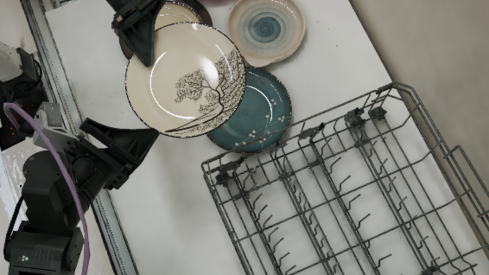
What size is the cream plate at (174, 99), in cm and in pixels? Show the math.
Physical size ≈ 21.5 cm
Opposite edges: (143, 123), (228, 37)
Size in pixels = √((228 − 143)² + (123 − 37)²) = 121 px
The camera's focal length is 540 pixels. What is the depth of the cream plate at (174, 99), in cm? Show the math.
Depth = focal length × physical size / size in pixels = 540 × 21.5 / 121 = 96.0 cm
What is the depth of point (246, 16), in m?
1.323
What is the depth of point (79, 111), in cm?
130.4
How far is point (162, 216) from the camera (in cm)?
121.0
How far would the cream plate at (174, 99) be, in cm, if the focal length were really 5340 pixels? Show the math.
Depth = focal length × physical size / size in pixels = 5340 × 21.5 / 121 = 948.8 cm
